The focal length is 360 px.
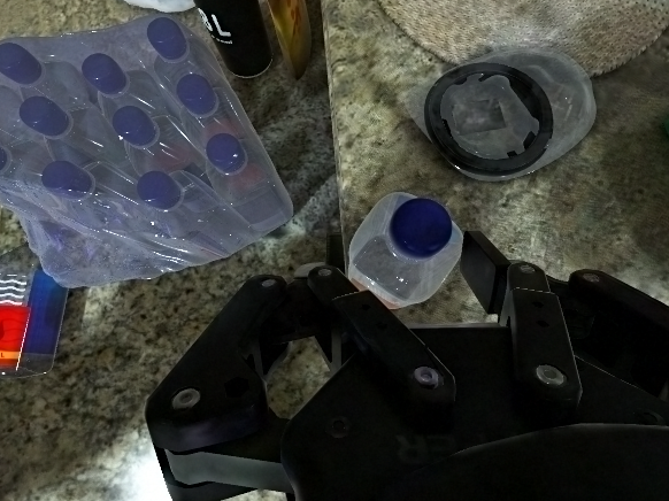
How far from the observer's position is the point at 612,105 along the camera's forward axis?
1.215ft

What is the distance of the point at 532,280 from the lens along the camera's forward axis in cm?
11.5

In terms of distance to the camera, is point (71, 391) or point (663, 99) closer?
point (663, 99)

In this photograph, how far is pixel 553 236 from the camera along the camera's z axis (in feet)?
1.145

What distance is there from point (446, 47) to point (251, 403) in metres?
0.420

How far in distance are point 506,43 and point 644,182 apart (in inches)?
8.01

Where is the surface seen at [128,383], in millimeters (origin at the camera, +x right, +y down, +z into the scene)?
(-255, 165, 458)

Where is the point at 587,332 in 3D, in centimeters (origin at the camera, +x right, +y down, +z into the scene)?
(8.6, 2.8, 12.0)

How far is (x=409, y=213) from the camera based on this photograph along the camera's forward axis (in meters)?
0.172

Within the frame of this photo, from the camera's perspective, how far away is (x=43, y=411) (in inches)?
17.93

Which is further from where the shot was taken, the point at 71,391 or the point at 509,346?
the point at 71,391

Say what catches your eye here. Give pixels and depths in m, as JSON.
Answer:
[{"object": "plastic packaging", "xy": [524, 101], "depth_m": 0.353}, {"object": "water bottle pack", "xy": [198, 239], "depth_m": 0.370}, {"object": "snack pouch", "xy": [289, 4], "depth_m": 0.423}]

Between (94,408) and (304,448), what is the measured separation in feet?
1.665

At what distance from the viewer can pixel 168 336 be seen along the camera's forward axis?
46.6 cm

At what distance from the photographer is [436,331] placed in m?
0.095

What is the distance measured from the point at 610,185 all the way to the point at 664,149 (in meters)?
0.072

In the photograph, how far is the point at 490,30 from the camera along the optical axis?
1.257 feet
